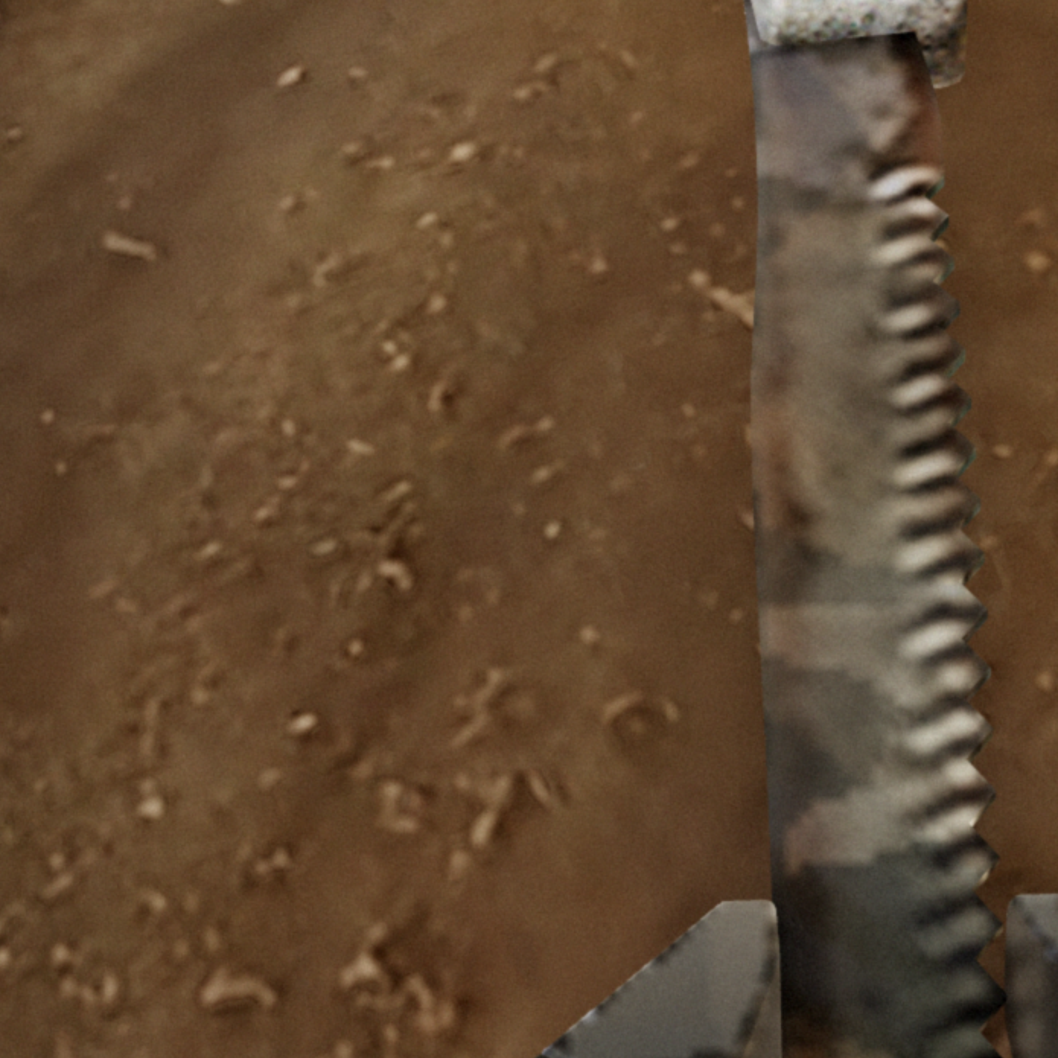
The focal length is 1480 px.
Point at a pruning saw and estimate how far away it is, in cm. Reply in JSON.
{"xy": [859, 376], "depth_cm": 13.5}
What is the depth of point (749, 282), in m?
0.22
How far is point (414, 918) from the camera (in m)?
0.18
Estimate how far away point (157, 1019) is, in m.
0.18
